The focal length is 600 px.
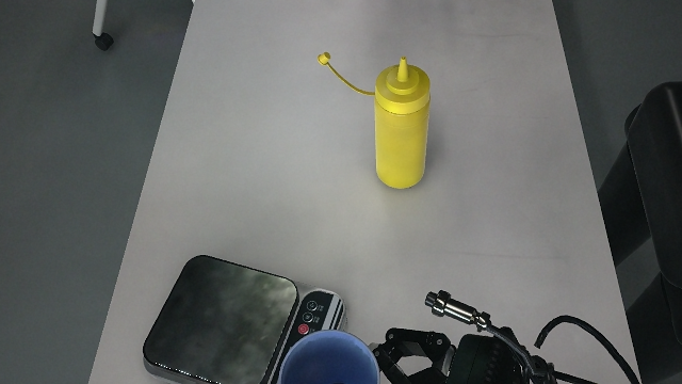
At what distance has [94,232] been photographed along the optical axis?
1674mm

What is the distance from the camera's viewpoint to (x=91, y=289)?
1573mm

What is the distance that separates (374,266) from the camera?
72.7 cm

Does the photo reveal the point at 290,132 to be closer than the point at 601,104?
Yes

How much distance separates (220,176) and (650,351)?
648 mm

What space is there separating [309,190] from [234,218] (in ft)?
0.343

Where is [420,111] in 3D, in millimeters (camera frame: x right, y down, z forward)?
(89, -90, 670)

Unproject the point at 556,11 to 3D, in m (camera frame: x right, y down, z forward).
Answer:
(0.744, -0.623, 2.055)

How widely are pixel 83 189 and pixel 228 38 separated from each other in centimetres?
100.3

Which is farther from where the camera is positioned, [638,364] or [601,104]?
[601,104]

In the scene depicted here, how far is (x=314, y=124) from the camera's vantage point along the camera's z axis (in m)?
0.861

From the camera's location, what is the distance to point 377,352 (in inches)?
20.20

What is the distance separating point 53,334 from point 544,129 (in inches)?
51.03

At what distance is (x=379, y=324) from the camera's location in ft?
2.247

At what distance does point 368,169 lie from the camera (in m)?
0.810

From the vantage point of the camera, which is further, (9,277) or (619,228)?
(9,277)

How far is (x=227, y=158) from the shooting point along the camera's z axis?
83.7 centimetres

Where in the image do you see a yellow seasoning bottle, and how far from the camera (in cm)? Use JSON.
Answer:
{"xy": [400, 132], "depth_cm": 69.1}
